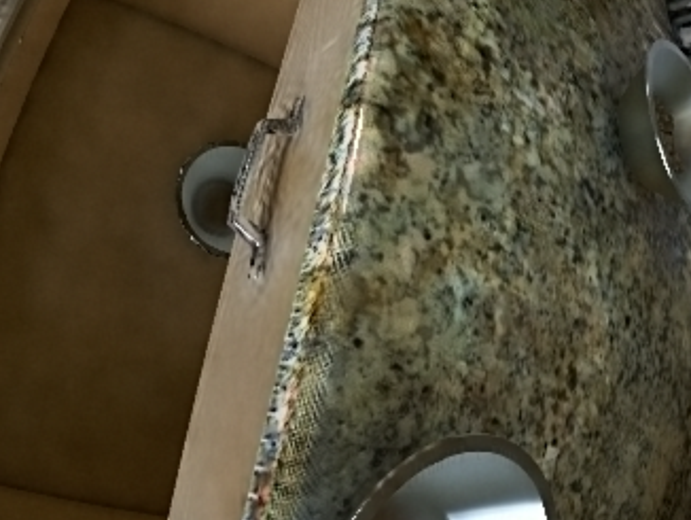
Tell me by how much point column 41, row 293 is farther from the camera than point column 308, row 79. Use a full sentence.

Along the depth axis, point column 41, row 293 lies beyond point column 308, row 79 by 18.3 cm.

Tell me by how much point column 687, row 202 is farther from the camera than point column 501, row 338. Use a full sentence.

Along the depth axis, point column 687, row 202 lies beyond point column 501, row 338 by 5.6 cm.

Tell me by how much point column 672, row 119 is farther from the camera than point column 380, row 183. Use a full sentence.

Along the depth axis, point column 672, row 119 lies beyond point column 380, row 183 by 15.6 cm.

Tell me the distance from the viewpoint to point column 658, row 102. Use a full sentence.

The image puts point column 658, row 102 at a depth of 42.9 cm.

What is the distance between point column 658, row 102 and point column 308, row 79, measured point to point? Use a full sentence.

The distance from point column 658, row 102 to point column 308, row 79 is 28.5 cm.

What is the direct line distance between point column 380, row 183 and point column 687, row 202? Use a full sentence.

The 3D distance between point column 380, row 183 and point column 687, row 202 comes to 24.1 cm.

